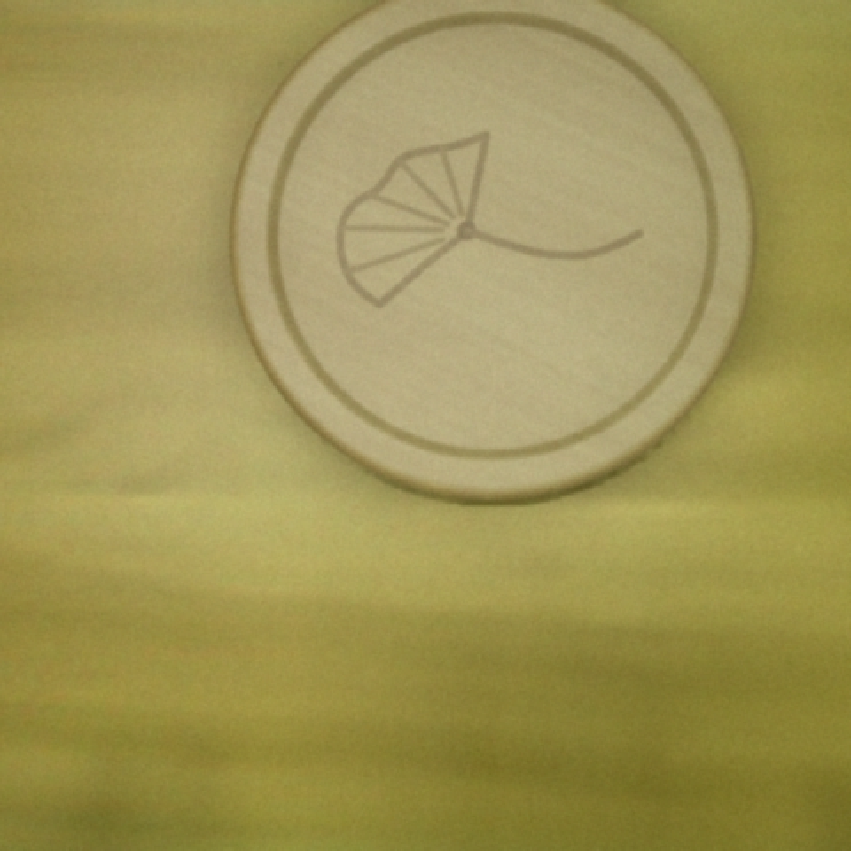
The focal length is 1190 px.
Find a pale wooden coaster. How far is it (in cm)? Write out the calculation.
Location: (401, 222)
Endpoints: (229, 249), (757, 249)
Apparent size = 757 - 229 = 528 px
Real size: about 7.7 cm
Depth = focal length * real size / apparent size = 1190 * 7.7 / 528 = 17.4 cm
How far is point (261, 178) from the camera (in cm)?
17.4
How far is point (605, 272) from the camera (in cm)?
17.3
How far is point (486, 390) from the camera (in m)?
0.173
